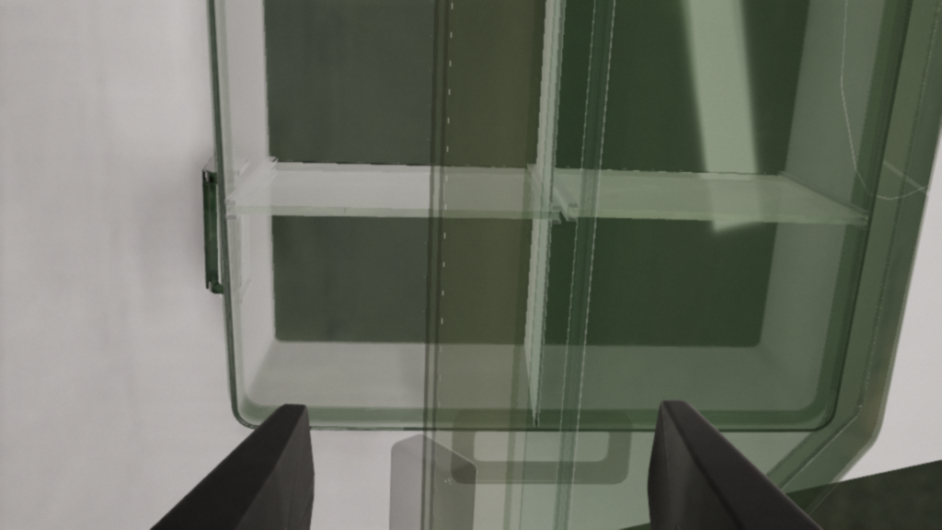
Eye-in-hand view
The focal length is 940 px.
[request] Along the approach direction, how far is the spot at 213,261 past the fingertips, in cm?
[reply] Approximately 8.0 cm.
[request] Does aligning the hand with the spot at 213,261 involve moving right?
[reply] No
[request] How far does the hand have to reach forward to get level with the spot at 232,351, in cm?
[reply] Something like 6.5 cm.
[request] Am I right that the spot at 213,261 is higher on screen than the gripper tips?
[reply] Yes.
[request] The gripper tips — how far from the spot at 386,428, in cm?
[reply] Distance is 8.5 cm.
